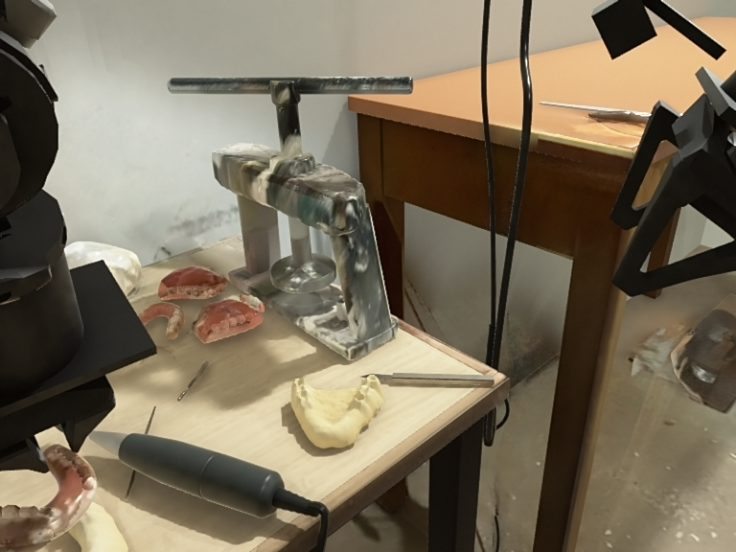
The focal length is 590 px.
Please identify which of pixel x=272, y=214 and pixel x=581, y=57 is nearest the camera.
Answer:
pixel x=272, y=214
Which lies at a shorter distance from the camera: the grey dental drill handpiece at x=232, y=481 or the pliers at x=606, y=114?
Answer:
grey dental drill handpiece
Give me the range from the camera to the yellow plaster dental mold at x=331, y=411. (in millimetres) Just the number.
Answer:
401
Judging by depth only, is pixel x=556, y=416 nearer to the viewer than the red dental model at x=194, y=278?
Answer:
No.
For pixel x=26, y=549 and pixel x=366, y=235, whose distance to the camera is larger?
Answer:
pixel x=366, y=235
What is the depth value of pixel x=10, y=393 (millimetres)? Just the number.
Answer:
240
